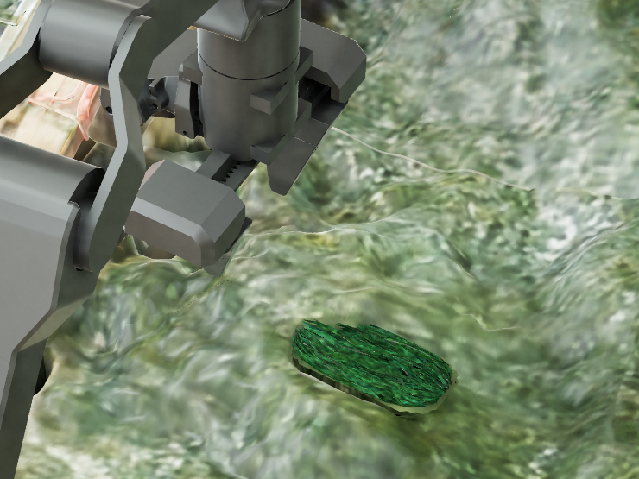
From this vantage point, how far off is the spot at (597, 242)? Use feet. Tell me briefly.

Depth: 5.0ft.

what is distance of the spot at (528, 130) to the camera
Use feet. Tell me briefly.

I'd estimate 5.3ft.

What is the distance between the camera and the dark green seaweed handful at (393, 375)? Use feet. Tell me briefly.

Roughly 4.6ft from the viewpoint.

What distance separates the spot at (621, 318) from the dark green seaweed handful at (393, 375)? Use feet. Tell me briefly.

0.6ft

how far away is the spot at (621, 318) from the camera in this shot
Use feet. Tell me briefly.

Its depth is about 4.8ft.

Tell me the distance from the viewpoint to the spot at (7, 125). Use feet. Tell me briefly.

4.8ft.

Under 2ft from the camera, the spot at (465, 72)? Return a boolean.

False

